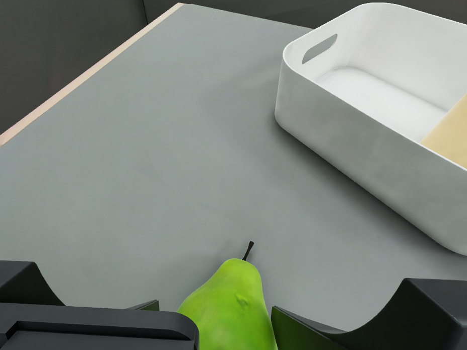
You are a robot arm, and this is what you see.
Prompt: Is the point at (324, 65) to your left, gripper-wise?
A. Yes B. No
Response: B

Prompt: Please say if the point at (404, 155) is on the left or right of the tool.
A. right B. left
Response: A

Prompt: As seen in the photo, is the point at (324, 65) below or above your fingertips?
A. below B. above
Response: B

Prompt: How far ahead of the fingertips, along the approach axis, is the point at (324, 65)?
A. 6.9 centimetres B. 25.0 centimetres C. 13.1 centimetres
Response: B

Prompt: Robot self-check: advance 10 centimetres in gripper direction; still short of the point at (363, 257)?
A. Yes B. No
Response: B

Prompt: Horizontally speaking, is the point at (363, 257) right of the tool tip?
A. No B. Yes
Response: B

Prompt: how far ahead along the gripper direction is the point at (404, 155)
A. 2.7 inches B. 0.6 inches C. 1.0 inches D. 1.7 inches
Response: A

